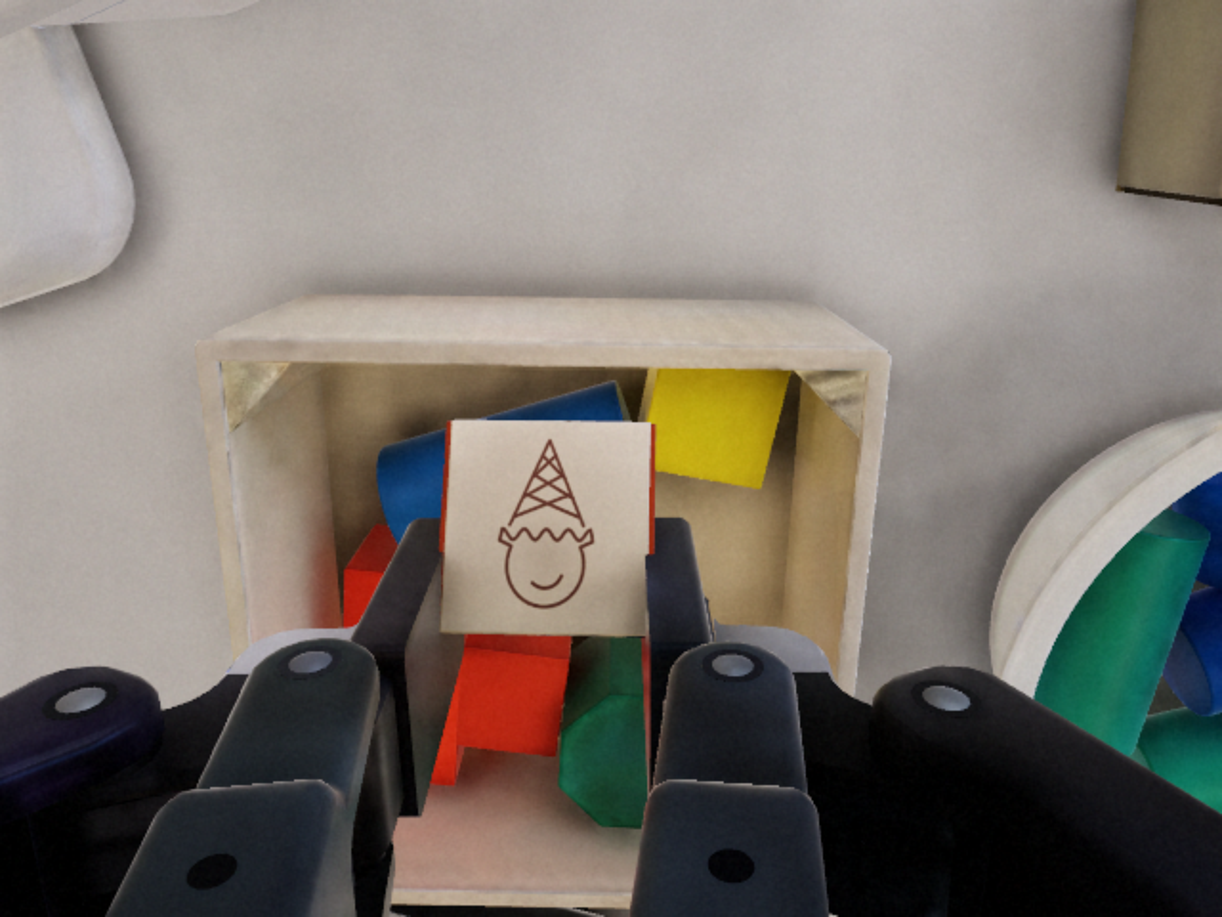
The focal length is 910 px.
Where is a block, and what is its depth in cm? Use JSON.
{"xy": [562, 560], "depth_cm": 11.5}
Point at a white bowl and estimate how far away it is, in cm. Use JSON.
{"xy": [1096, 493], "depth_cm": 21.3}
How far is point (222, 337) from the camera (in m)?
0.171
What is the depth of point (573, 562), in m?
0.115
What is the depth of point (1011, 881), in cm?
8.5
